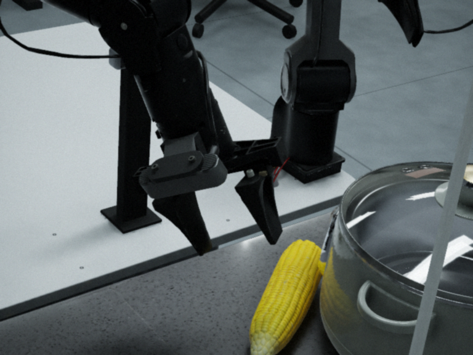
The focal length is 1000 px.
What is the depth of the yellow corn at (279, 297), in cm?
95.8
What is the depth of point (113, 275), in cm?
121.0
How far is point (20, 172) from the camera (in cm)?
138.8
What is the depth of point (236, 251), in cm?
109.1
